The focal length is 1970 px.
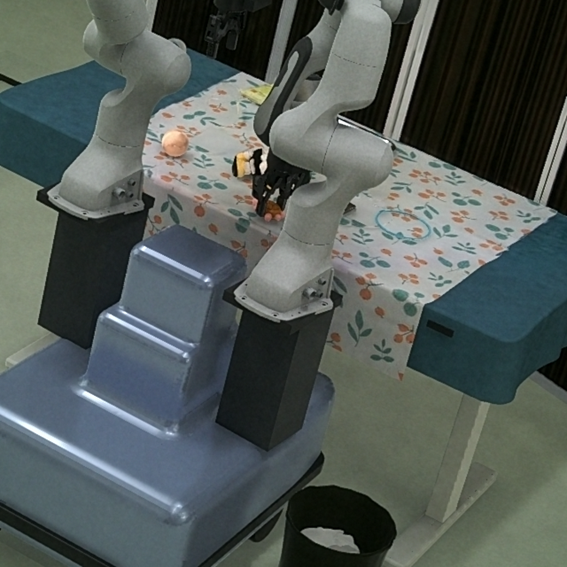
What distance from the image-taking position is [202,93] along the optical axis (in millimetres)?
4945

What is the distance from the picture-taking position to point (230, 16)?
173.51 inches

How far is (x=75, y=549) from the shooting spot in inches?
161.41

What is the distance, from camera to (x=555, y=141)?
5.019 meters

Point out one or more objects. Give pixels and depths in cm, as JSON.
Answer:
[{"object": "pale orange ball", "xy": [170, 143], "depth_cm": 456.0}]

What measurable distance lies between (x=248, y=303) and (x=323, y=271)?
17.1cm

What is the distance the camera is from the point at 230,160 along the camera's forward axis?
464.2 cm

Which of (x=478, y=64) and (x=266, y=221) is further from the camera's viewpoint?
(x=478, y=64)

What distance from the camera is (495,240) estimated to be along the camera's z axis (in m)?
4.589

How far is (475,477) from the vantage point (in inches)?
197.58

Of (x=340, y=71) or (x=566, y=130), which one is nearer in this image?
(x=340, y=71)

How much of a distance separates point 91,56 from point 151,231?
512mm

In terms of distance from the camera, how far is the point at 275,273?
13.167 ft

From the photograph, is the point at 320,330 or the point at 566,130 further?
the point at 566,130

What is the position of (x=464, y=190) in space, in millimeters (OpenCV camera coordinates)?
(440, -225, 4790)

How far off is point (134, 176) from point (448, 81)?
50.57 inches

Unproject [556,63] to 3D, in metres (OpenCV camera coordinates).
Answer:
(0.690, -0.556, 4.979)

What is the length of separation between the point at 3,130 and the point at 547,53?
1.389 meters
